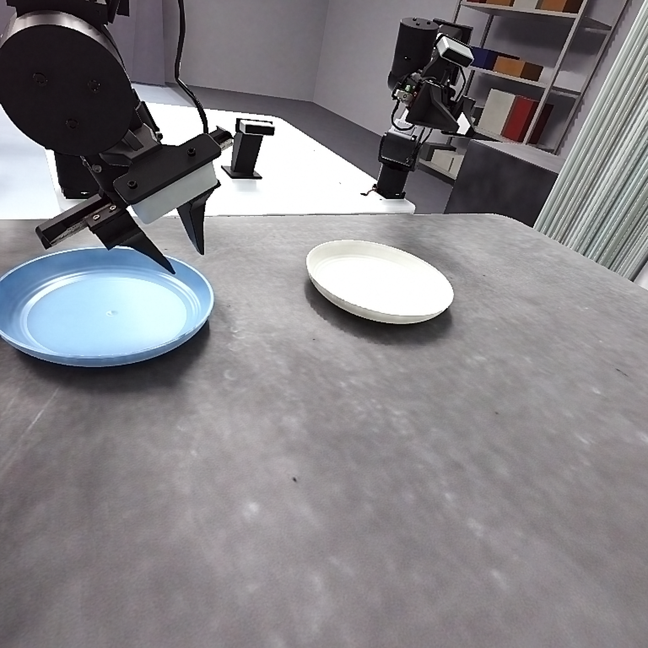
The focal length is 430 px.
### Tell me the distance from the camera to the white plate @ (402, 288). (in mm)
I'd estimate 604 millimeters.

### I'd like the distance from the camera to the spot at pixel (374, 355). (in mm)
The camera is 471 millimeters from the spot at pixel (374, 355).

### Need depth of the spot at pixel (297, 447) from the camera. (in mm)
Approximately 350 millimeters.

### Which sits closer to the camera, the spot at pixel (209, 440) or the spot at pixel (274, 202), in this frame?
Should be the spot at pixel (209, 440).

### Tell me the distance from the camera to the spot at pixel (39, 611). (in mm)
The depth is 229 millimeters.

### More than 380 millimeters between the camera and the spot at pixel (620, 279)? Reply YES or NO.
YES

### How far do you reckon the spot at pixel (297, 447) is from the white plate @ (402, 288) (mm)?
322 millimeters

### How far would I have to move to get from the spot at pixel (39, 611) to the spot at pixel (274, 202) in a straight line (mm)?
They're about 675 millimeters apart.

